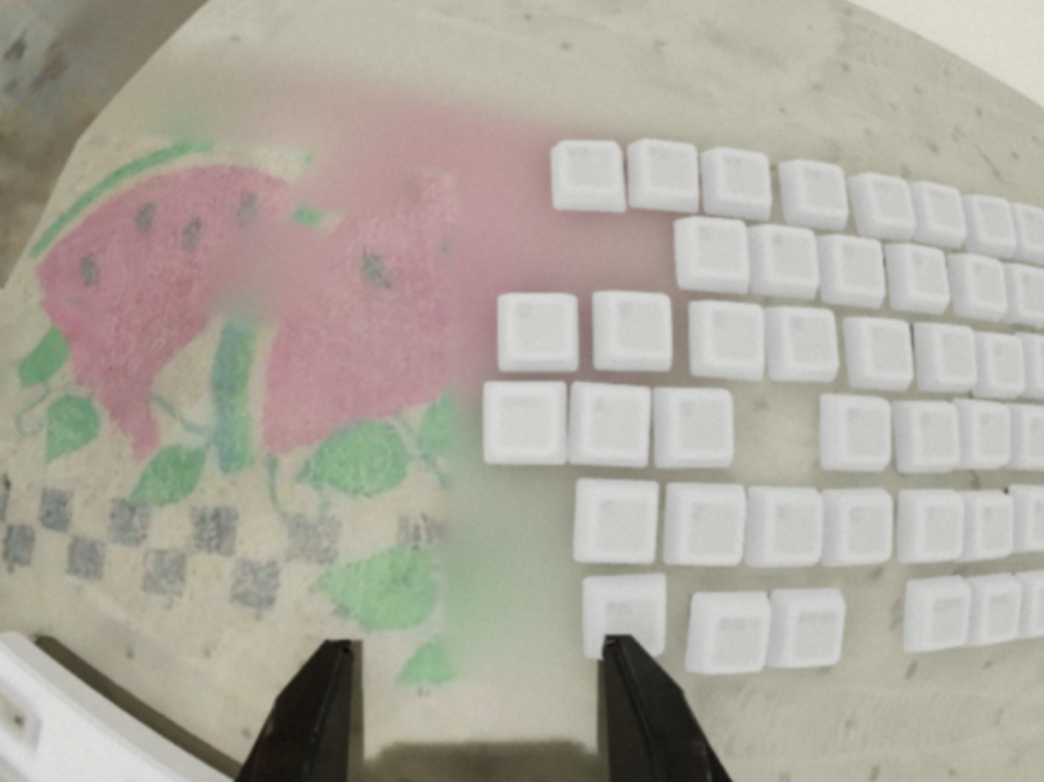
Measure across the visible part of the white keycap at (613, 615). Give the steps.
Real size ~ 1.6 cm
Edges: (582, 615), (666, 615)
Size in pixels = 666 - 582 = 84 px
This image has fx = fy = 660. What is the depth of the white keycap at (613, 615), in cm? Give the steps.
Distance from the camera = focal length * real size / size in pixels = 660 * 1.6 / 84 = 12.6 cm
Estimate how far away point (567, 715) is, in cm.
11.8
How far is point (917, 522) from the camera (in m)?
0.116
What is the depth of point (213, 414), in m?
0.131
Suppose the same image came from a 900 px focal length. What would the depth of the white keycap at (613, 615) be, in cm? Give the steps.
Distance from the camera = focal length * real size / size in pixels = 900 * 1.6 / 84 = 17.1 cm
